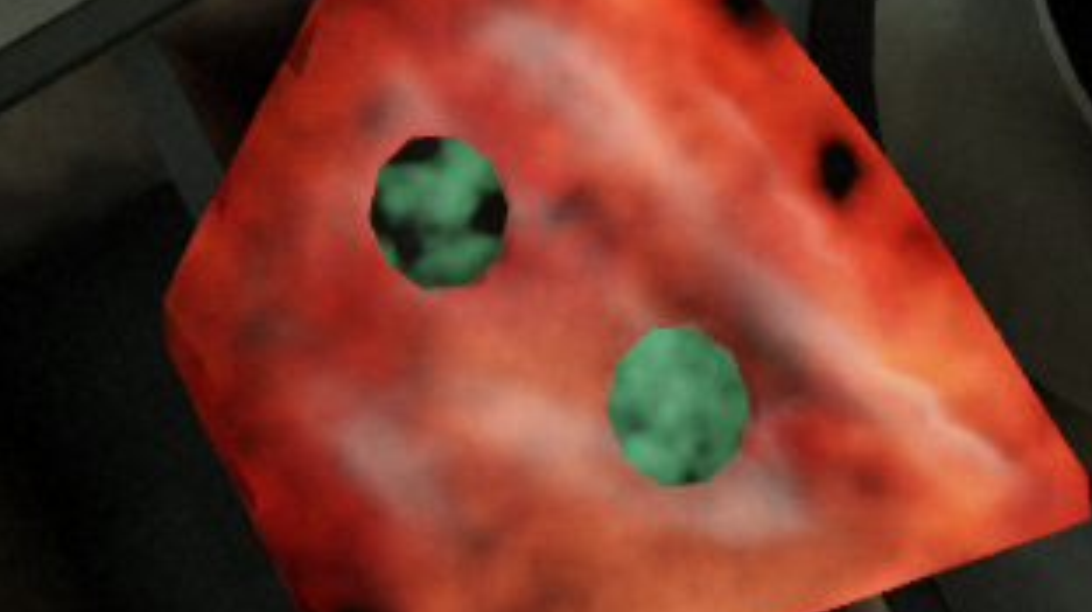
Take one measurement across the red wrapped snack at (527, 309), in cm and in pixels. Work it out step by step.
Actual span ~ 6.0 cm
Opposite edges: (224, 464), (868, 136)
Span in the image = sqrt((868 - 224)**2 + (464 - 136)**2) = 723 px
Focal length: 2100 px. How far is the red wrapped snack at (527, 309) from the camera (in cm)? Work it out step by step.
Depth = focal length * actual span / span in the image = 2100 * 6.0 / 723 = 17.4 cm
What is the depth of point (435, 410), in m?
0.171
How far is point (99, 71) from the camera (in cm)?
18.1
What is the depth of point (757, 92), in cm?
17.5
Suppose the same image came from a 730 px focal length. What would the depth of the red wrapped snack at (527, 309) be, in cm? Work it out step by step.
Depth = focal length * actual span / span in the image = 730 * 6.0 / 723 = 6.1 cm
